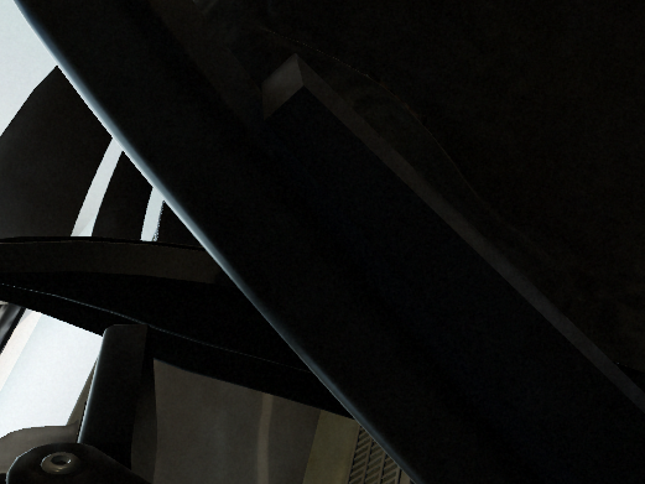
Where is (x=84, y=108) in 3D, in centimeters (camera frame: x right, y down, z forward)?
(-11.9, -6.7, 51.9)

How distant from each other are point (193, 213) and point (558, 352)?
0.189ft

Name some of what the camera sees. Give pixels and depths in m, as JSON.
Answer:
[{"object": "black office chair", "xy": [447, 347], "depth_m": 0.163}]

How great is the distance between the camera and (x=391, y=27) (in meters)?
0.481

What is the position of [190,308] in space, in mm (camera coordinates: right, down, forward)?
(-27, 14, 212)

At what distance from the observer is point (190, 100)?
12.7 centimetres

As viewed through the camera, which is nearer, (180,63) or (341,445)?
(180,63)

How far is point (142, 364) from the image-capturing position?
0.465 ft

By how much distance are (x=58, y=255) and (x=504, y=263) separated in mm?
95

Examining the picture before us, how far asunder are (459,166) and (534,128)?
50 millimetres

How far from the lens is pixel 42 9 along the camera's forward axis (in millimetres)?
122

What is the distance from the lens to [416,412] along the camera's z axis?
5.61 inches

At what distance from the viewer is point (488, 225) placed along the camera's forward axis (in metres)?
0.434

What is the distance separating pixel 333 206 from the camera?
0.520 ft

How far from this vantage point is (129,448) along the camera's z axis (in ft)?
0.397

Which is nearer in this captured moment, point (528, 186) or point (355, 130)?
point (355, 130)

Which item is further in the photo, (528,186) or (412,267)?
(528,186)
